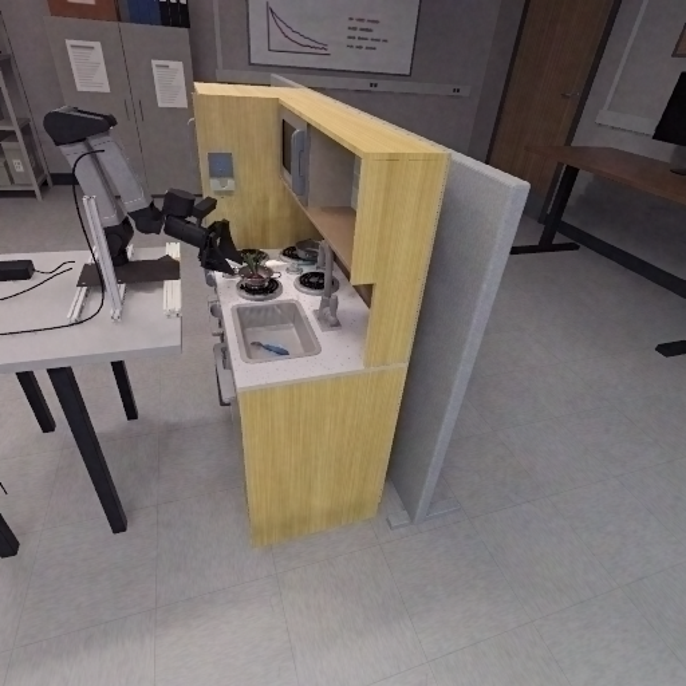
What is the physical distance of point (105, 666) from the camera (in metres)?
0.971

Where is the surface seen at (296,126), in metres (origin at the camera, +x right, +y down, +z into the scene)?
(-0.115, -0.539, 1.068)

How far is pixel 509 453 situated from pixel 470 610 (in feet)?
2.011

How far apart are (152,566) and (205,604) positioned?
0.191 metres

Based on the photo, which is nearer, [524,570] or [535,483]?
[524,570]

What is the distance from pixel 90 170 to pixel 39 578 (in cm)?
103.8

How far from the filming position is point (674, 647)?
1.091 metres

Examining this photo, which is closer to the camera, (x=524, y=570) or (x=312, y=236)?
(x=524, y=570)

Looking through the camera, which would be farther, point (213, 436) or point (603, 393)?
point (603, 393)

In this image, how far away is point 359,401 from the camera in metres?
1.012

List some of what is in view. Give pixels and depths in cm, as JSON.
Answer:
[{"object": "silver colander", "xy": [247, 269], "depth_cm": 120.9}, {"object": "tap spout", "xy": [327, 260], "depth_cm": 100.4}, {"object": "microwave door", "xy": [298, 140], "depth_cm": 101.4}]

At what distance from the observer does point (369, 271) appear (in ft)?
2.672

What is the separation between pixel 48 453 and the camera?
1.433 metres

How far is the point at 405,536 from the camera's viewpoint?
4.216ft

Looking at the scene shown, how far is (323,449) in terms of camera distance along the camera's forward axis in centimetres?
107.0

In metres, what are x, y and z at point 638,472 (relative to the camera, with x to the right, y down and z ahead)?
(1.074, 0.470, 1.560)

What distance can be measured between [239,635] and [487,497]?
2.774 ft

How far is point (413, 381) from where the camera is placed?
1.161 meters
